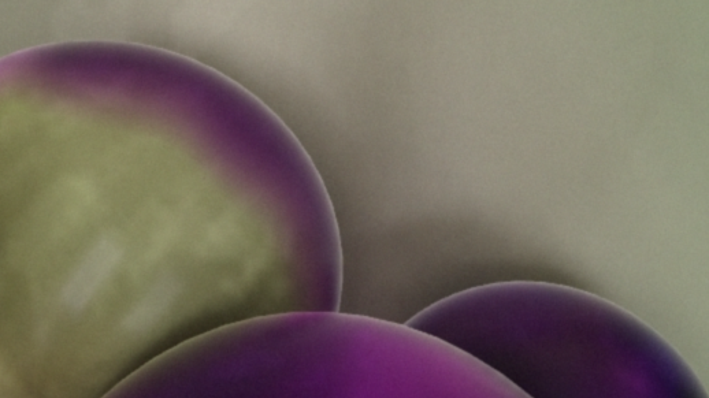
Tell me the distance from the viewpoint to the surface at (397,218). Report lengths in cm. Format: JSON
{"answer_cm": 15.4}

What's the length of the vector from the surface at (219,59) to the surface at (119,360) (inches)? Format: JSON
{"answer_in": 3.1}

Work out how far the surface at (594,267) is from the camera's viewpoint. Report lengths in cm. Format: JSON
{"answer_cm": 16.0}

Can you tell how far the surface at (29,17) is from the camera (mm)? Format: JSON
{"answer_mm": 140}

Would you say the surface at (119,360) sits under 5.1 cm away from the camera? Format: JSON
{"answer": false}

